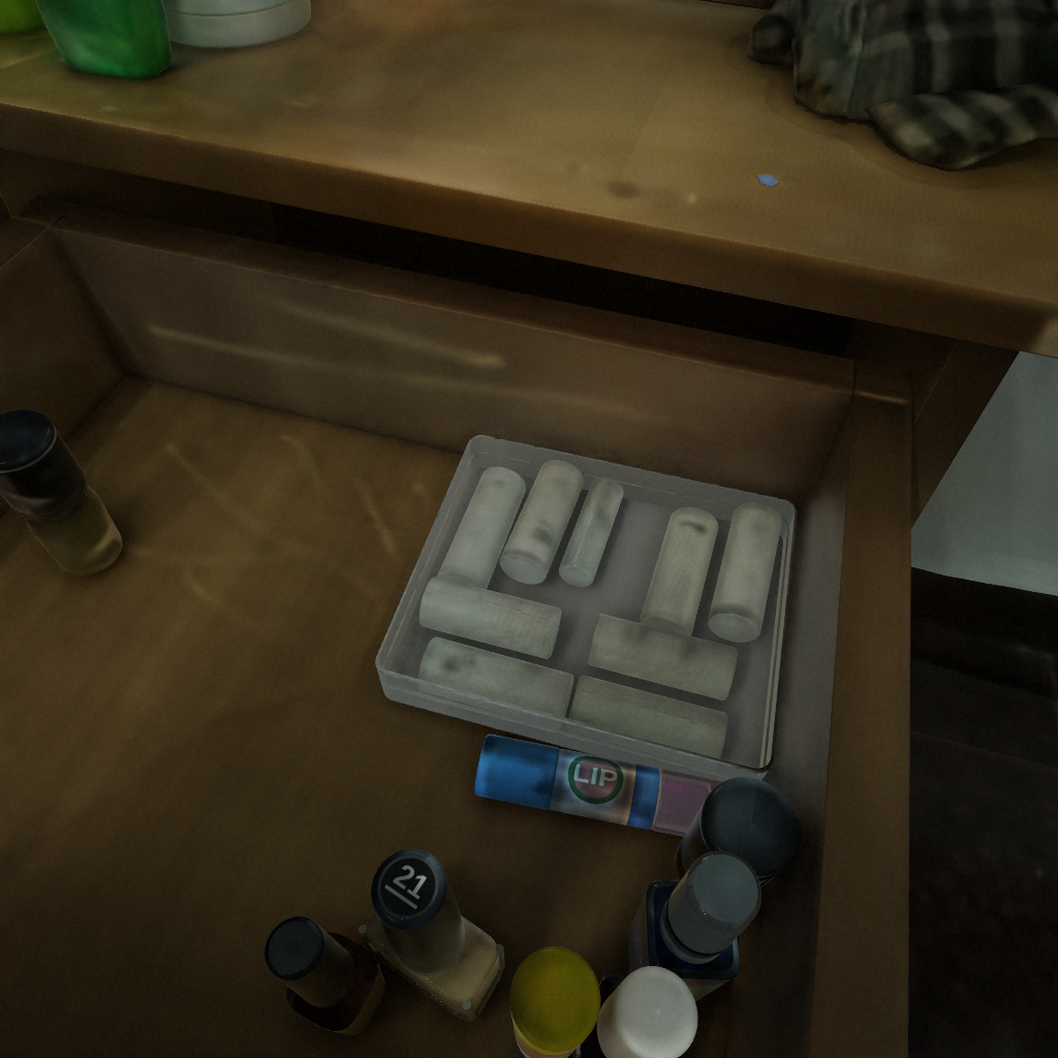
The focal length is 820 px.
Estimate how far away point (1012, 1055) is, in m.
0.641
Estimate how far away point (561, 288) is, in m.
0.438
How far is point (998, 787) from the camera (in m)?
0.781
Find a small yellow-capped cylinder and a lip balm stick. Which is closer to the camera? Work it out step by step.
Small yellow-capped cylinder: at (554, 986), depth ≈ 15.1 cm
Lip balm stick: at (507, 767), depth ≈ 23.2 cm
Comparison: 15.1 < 23.2
Closer: small yellow-capped cylinder
